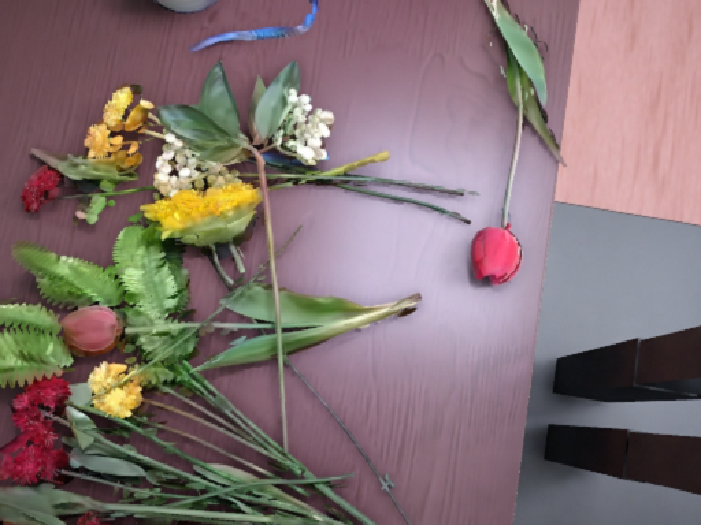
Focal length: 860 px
The camera sees the surface at x=445, y=144 at a depth of 73 centimetres.
From the lens, the green fern leaves at x=144, y=257 is about 69 centimetres away.
The distance from the red tulip at x=493, y=249 to the yellow flowers at x=190, y=212 is 24 centimetres.
Going straight from the green fern leaves at x=144, y=257 to the red flower at x=43, y=183 covers 10 centimetres.
The surface at x=227, y=401 appears at a camera distance of 67 centimetres.
The 3D distance between the surface at x=82, y=89 and the orange flower spray at x=93, y=140 comes to 6 centimetres.
The 3D distance between the green leaf branch at x=199, y=131 and the surface at x=62, y=494 comes to 29 centimetres.
Comparing the surface at x=698, y=505 with the orange flower spray at x=93, y=140, the nearer to the camera is the orange flower spray at x=93, y=140.
